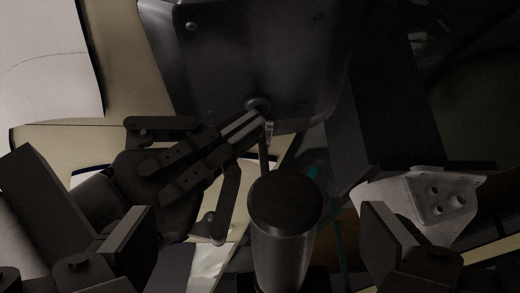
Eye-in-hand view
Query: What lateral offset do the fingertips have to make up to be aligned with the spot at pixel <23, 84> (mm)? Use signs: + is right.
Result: -205
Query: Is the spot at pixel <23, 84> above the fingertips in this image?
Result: yes
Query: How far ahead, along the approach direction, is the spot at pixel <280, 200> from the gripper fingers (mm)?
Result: 16
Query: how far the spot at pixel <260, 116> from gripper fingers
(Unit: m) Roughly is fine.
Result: 0.19
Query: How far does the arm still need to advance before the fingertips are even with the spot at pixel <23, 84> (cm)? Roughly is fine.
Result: 22
